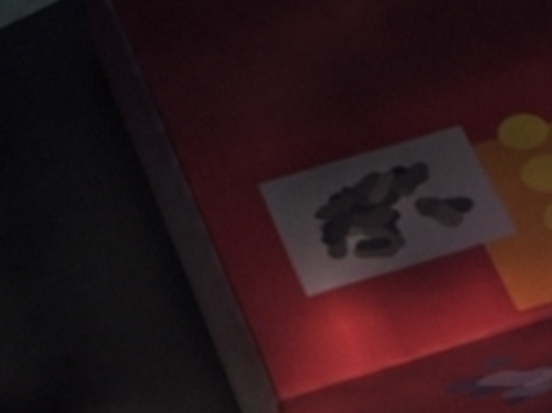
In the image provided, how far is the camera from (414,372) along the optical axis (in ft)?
1.959

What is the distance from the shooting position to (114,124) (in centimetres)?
74.4

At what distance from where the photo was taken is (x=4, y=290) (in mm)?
705

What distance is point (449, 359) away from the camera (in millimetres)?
598

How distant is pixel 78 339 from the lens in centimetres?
69.1

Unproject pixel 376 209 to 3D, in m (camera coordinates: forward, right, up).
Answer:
(0.623, 0.027, -0.001)

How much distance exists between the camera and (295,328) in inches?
23.63

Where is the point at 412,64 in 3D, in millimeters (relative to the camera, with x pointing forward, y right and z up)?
(656, 38, 40)

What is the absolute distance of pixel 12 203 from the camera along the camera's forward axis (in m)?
0.726

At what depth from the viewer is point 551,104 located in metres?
0.643

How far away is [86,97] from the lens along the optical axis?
29.62 inches

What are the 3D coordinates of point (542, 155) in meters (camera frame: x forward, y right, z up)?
(0.631, 0.072, 0.014)
